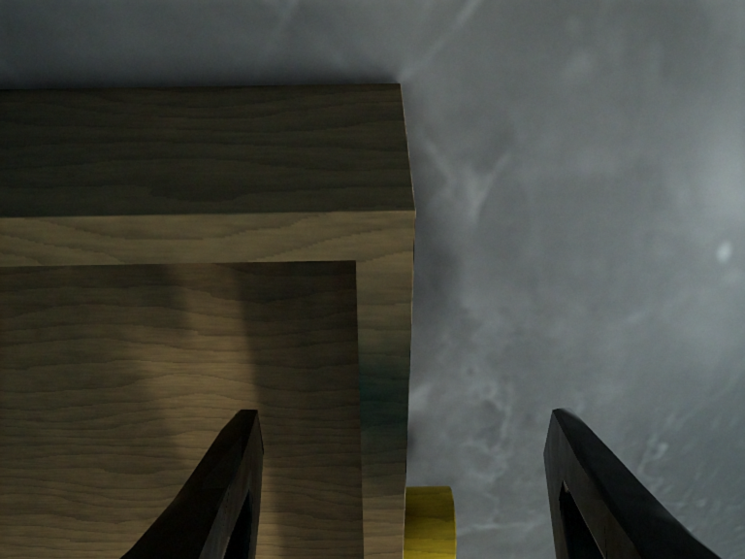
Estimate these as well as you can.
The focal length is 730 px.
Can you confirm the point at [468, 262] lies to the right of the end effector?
Yes.
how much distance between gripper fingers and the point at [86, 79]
About 85 mm.
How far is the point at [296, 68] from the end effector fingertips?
About 69 mm.
